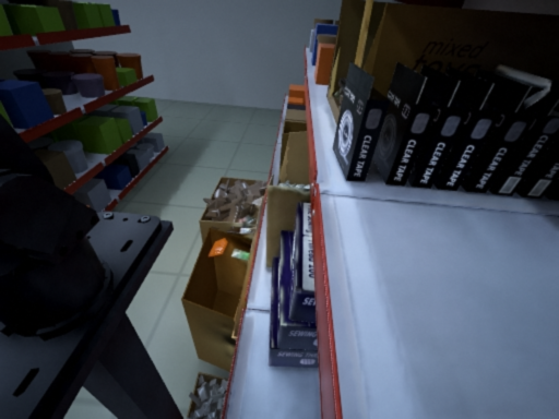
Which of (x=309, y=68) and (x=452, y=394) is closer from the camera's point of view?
(x=452, y=394)

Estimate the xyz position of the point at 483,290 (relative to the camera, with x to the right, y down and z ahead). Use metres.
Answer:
(0.200, 0.080, 0.254)

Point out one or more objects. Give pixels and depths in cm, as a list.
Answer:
- thread box [295, 335]: 40.2 cm
- black tape box [395, 168]: 38.4 cm

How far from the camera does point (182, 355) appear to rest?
1.11 metres

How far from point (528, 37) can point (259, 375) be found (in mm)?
700

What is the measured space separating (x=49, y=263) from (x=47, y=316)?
0.172ft

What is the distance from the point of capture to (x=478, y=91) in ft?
1.09

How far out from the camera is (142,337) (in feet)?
3.81

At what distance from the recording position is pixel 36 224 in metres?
0.12

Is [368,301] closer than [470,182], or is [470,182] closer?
[368,301]

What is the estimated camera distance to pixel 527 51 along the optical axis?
404 millimetres

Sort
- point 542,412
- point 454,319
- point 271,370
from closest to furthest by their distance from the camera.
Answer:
point 542,412, point 454,319, point 271,370

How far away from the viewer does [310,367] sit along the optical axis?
47.7 cm

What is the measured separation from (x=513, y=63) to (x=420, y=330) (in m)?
0.47

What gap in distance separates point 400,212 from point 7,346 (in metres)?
0.39

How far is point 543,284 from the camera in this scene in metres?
0.27

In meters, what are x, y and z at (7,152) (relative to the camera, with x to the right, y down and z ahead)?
(-0.124, -0.026, 0.118)

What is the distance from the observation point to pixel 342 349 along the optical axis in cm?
20.1
